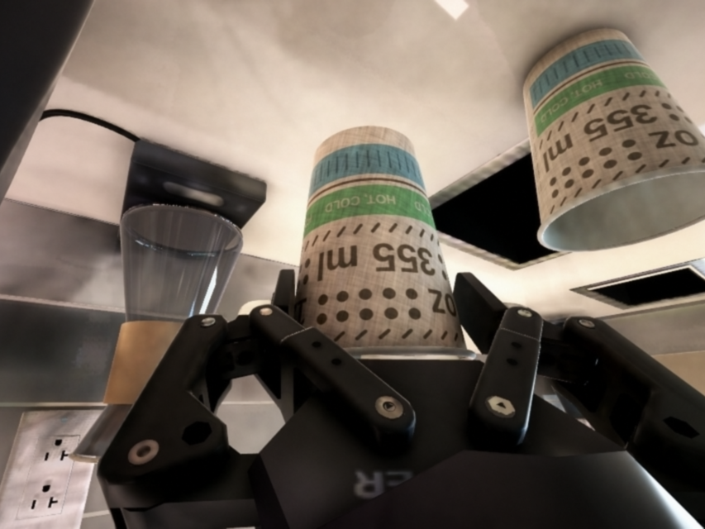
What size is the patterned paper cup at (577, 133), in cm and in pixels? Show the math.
Actual span ~ 13.1 cm
Endpoints: (528, 76), (666, 235)
Span in pixels = sqrt((666 - 528)**2 + (235 - 76)**2) = 211 px
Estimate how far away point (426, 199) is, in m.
0.167
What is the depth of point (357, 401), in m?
0.075
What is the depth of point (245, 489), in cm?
6.9
